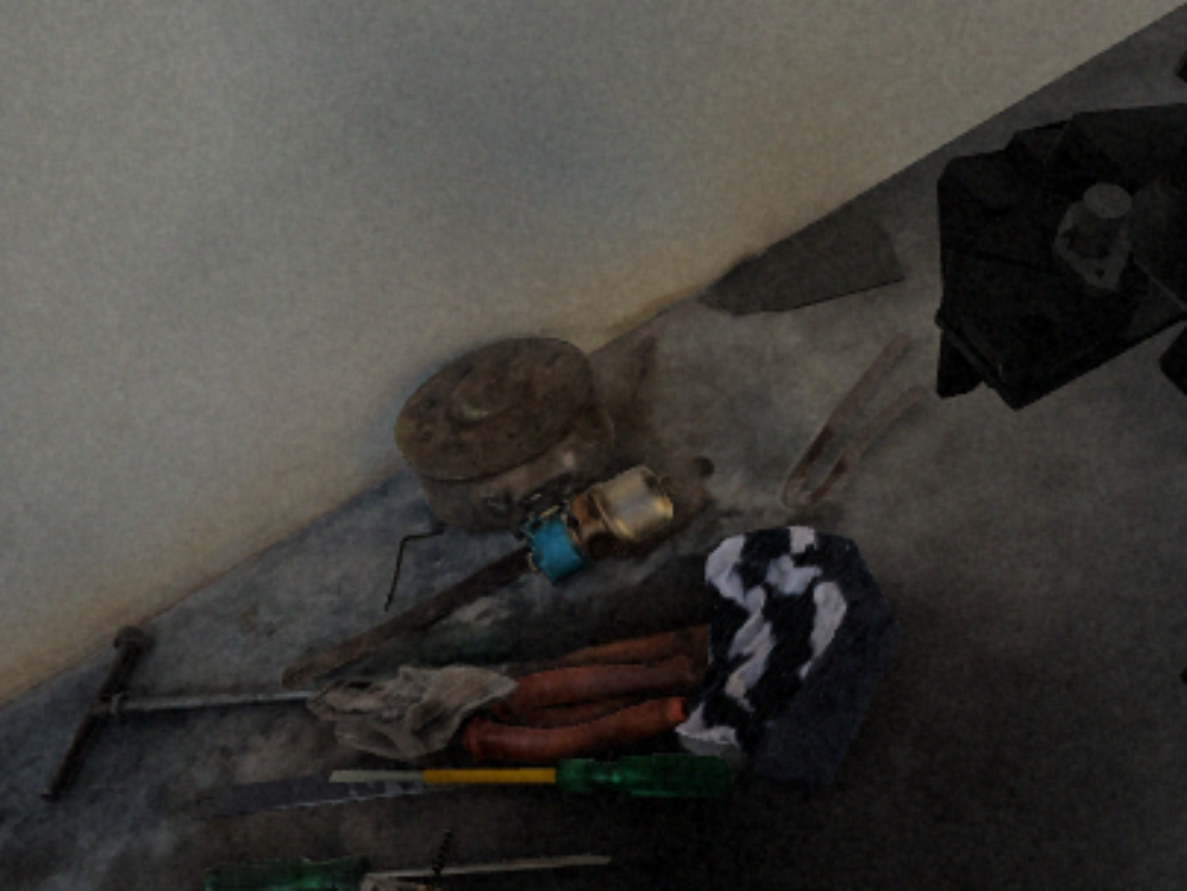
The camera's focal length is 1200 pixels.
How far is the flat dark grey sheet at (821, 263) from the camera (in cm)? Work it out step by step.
True size ≈ 15.4 cm
Edge pixels: (719, 304), (889, 236)
Size in pixels = √((889 − 719)² + (304 − 236)²) = 183 px
Distance = focal length × true size / size in pixels = 1200 × 15.4 / 183 = 101.0 cm
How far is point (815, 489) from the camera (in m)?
0.789
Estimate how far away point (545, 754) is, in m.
0.672
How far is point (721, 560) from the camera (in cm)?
73.2
